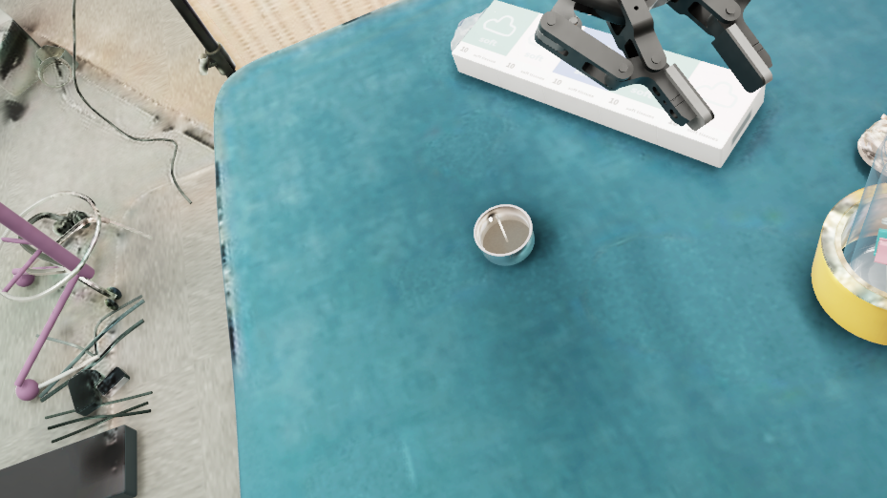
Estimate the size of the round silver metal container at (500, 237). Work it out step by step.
True size: about 5.3 cm
Edge pixels: (496, 206), (511, 265)
Apparent size = sqrt((511 - 496)^2 + (265 - 206)^2) = 61 px
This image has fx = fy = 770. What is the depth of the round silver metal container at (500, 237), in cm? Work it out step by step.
Distance from the camera = focal length * true size / apparent size = 770 * 5.3 / 61 = 66.9 cm
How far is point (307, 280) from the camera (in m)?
0.717
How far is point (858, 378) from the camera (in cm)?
52.8
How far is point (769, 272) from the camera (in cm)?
58.5
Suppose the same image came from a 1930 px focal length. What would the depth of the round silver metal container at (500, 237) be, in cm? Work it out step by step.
Distance from the camera = focal length * true size / apparent size = 1930 * 5.3 / 61 = 167.7 cm
